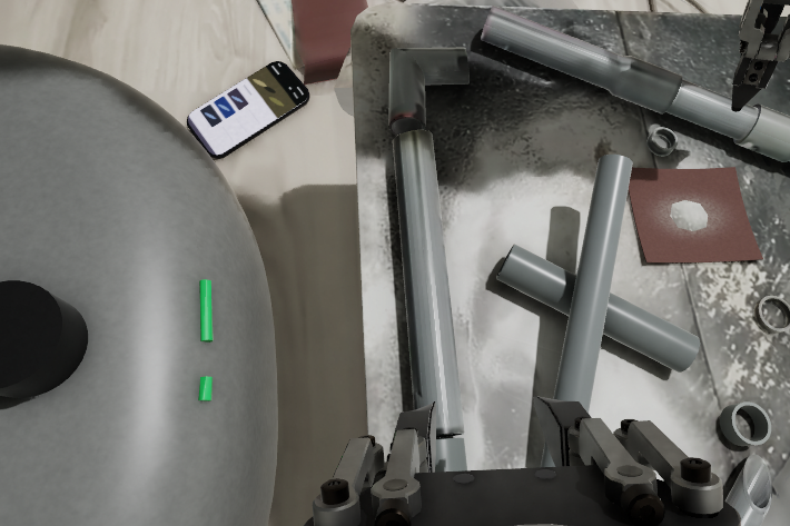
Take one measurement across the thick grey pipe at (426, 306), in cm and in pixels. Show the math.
Real size: about 20.1 cm
Edges: (408, 131), (441, 436)
Apparent size = sqrt((441 - 408)^2 + (436 - 131)^2) = 307 px
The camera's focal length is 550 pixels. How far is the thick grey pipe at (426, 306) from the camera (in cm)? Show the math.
Distance = focal length * real size / apparent size = 550 * 20.1 / 307 = 36.0 cm
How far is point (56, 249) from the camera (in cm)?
34.2
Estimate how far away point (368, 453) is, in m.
0.149
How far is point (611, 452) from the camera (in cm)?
13.2
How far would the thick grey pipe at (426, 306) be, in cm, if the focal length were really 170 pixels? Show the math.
Distance = focal length * real size / apparent size = 170 * 20.1 / 307 = 11.1 cm
